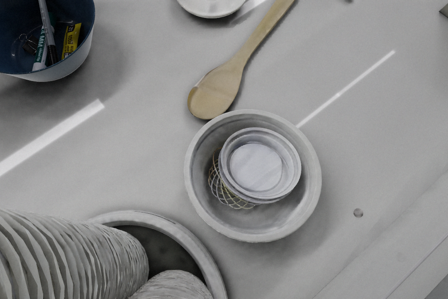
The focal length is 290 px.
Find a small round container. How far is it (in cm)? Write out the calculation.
Pixel: (249, 177)
Edge pixels: (221, 163), (300, 163)
Apparent size = 300 - 221 = 79 px
Physical size ≈ 9.1 cm
Depth = focal length · physical size / apparent size = 290 · 9.1 / 79 = 33.4 cm
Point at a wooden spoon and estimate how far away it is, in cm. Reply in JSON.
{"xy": [215, 94], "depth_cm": 41.2}
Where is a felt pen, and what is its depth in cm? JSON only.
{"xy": [41, 3], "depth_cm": 43.1}
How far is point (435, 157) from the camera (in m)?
0.38
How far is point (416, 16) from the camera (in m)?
0.46
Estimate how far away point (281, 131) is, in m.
0.35
